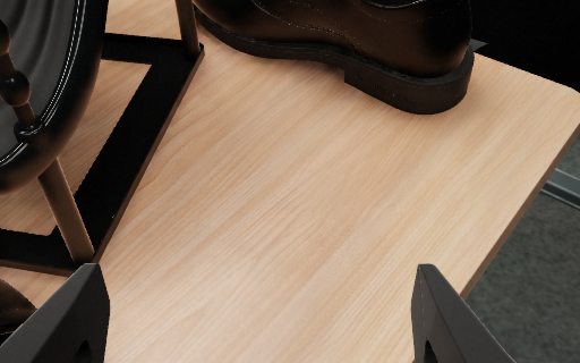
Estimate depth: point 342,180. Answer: approx. 47.5 cm
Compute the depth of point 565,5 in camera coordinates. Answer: approx. 140.8 cm
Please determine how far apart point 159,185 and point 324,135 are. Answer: approx. 13.2 cm
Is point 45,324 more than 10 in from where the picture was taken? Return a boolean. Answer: false
